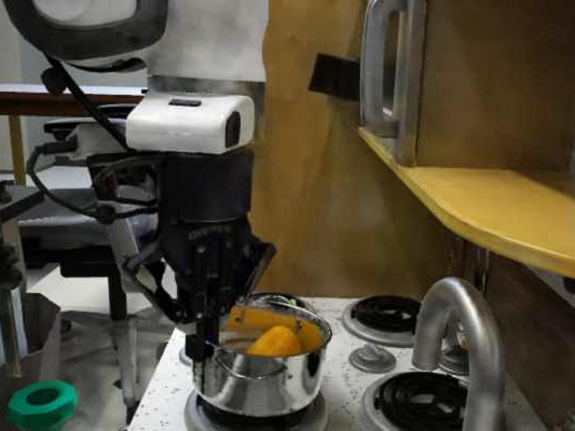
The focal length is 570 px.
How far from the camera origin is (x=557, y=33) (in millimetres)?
422

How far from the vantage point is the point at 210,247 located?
449mm

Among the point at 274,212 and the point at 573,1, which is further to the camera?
the point at 274,212

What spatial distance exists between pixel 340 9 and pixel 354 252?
1.060ft

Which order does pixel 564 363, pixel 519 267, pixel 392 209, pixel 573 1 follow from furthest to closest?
1. pixel 392 209
2. pixel 519 267
3. pixel 564 363
4. pixel 573 1

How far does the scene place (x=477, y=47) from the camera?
0.426m

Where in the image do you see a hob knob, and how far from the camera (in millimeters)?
[369, 351], 637 millimeters

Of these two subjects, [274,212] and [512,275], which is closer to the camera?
[512,275]

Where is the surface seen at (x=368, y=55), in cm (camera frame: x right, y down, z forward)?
(6.4, -12.6, 44.9)

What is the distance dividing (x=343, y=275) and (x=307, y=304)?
0.076 meters

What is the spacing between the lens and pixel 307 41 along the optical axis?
2.383ft

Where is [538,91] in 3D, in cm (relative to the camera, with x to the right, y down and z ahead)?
(19.1, -9.5, 43.2)

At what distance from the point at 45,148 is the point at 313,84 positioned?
392 millimetres

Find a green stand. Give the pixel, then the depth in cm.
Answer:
(40,398), 121.0 cm

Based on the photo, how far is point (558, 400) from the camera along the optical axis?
50.6 centimetres

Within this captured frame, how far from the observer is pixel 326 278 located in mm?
806

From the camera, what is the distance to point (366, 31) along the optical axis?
17.63 inches

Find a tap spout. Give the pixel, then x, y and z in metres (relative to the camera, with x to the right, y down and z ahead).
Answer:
(466, 309), at (0.102, 0.054, 0.324)

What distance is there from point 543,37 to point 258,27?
0.211 meters

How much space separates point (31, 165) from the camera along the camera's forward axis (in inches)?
16.57

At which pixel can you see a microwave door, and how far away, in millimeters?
(389, 39), 579 millimeters
